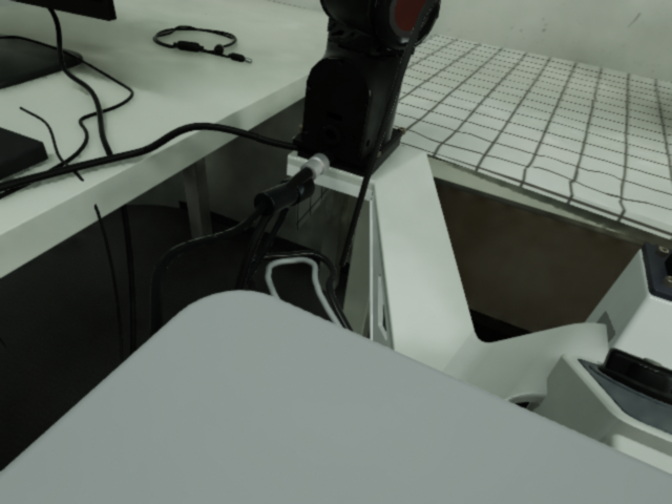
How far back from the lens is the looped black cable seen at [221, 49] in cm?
~66.6 cm
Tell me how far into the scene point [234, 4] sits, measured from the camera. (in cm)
~97.9 cm
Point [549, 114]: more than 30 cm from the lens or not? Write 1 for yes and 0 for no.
1
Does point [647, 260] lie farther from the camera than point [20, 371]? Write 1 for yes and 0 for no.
0
